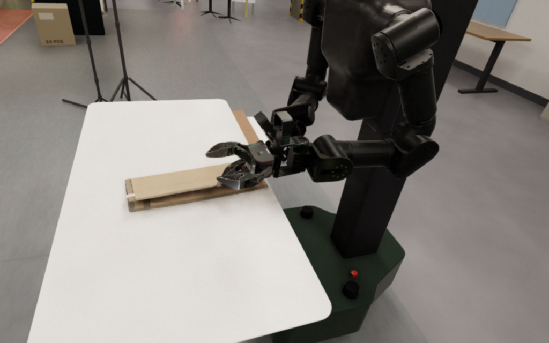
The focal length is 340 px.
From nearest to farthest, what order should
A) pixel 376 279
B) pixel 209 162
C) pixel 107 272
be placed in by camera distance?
pixel 107 272
pixel 209 162
pixel 376 279

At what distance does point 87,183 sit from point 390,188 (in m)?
1.06

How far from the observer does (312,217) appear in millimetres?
1706

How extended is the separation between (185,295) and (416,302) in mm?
1409

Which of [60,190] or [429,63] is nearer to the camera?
[429,63]

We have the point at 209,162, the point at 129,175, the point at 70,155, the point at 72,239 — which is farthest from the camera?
the point at 70,155

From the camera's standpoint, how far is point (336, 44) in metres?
0.98

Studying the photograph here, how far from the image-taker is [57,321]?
2.164 ft

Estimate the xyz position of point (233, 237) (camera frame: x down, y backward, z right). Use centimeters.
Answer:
(17.5, -89.6, -10.9)

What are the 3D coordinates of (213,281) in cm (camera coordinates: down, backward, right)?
(25.2, -77.5, -14.1)

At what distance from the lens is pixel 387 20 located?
0.79 metres

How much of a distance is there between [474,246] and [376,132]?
1.42 meters

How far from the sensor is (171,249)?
2.752 feet

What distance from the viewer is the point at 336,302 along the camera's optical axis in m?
1.31

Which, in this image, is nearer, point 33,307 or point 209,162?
point 209,162

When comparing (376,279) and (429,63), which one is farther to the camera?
(376,279)

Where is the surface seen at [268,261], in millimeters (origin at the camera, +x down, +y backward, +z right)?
(225, -839, -14)

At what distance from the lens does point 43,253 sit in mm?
1743

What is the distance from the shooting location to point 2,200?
2026 millimetres

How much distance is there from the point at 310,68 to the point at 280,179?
1.32 m

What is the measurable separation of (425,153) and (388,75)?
25.0cm

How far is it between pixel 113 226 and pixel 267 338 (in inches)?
36.98

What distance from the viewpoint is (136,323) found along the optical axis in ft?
2.21
